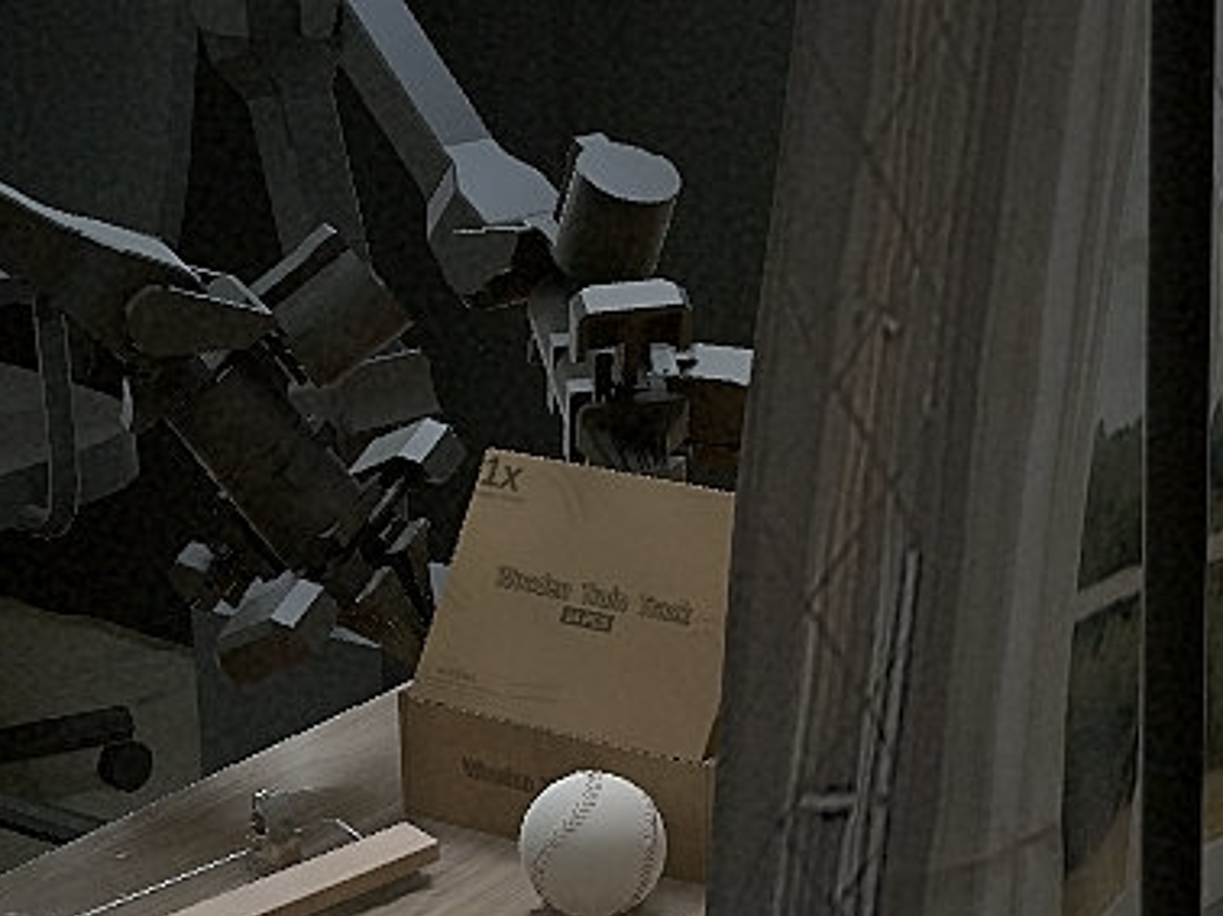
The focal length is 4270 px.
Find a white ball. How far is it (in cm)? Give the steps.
Position in the image: (580, 820)
Endpoints: (521, 844), (665, 844)
Size in the image = 665 − 521 = 144 px
Physical size ≈ 7.1 cm
Depth = focal length × physical size ÷ size in the image = 4270 × 7.1 ÷ 144 = 210.5 cm
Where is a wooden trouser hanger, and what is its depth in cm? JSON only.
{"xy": [318, 885], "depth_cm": 213.3}
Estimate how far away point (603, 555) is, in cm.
221.1
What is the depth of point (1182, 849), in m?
1.446
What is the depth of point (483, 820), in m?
2.241
